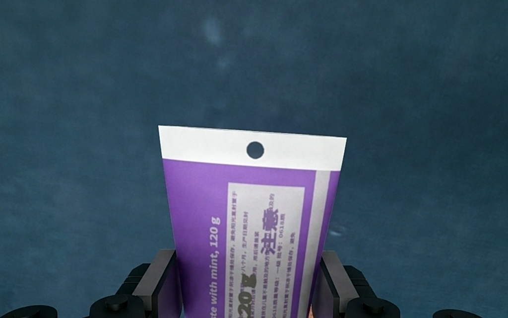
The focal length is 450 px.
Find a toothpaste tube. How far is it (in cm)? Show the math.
Pixel: (246, 250)
Endpoints: (171, 221), (327, 230)
Apparent span = √((327 - 171)² + (230 - 221)²) = 156 px
Real span ≈ 4.6 cm
Depth = focal length × real span / apparent span = 450 × 4.6 / 156 = 13.3 cm
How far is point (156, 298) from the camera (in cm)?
11.2
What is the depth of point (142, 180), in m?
0.329
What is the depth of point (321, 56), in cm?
29.4
